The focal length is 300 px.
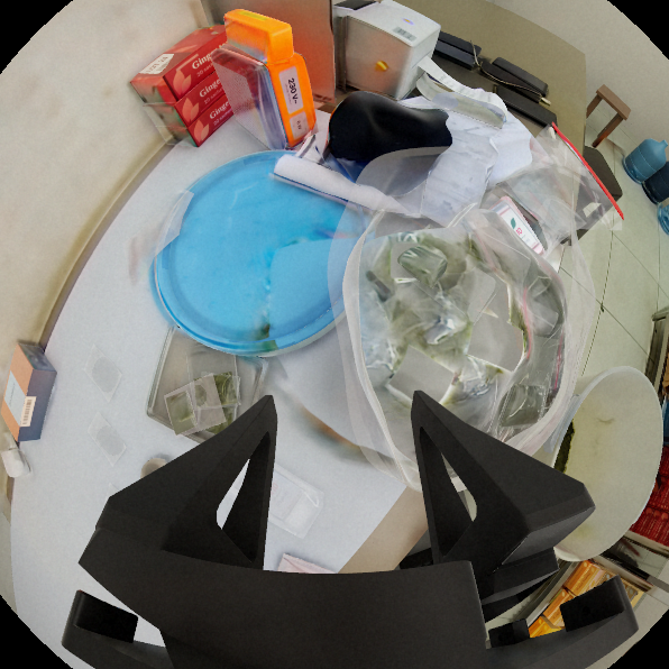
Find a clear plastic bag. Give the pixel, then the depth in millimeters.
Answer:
[452, 295], 222 millimeters

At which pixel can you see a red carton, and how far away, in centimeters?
(175, 116), 36.7 centimeters

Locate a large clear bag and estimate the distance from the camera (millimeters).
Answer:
(530, 191), 225 millimeters

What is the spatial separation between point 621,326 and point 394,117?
5.833 feet

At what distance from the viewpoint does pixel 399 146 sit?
0.357 m

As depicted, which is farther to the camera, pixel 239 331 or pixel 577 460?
pixel 577 460

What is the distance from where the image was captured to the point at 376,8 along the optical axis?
28.1 cm

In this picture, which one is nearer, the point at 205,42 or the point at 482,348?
the point at 482,348

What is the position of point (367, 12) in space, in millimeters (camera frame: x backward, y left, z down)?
(-275, -51, -532)

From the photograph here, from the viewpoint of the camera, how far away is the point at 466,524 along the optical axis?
7.8 cm

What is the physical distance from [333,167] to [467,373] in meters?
0.347

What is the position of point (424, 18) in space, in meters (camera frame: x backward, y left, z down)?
(-0.304, -0.165, -0.595)

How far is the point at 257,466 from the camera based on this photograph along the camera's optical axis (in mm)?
96

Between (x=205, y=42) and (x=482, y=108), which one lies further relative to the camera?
(x=482, y=108)

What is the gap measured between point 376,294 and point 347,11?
19.15 inches

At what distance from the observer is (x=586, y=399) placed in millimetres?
484

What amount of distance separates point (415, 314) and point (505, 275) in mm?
98

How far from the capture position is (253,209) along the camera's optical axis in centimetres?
39.8

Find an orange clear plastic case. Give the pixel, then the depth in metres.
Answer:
(259, 104), 0.326 metres

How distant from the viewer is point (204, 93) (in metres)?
0.371

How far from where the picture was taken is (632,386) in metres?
0.337
